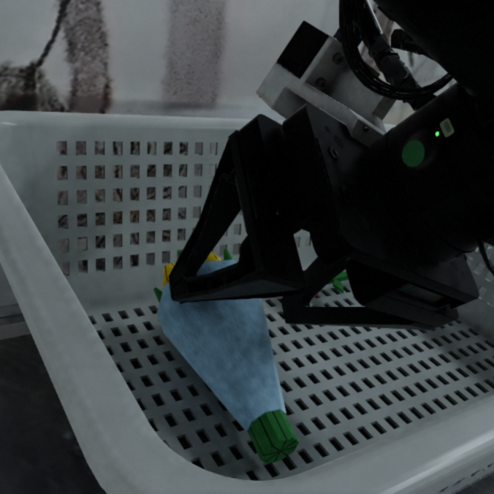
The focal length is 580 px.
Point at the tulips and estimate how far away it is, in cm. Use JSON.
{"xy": [223, 333], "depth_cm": 26.9}
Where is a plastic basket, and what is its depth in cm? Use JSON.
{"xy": [461, 450], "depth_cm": 13.9}
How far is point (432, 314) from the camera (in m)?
0.26
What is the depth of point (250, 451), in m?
0.26
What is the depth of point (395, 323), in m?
0.27
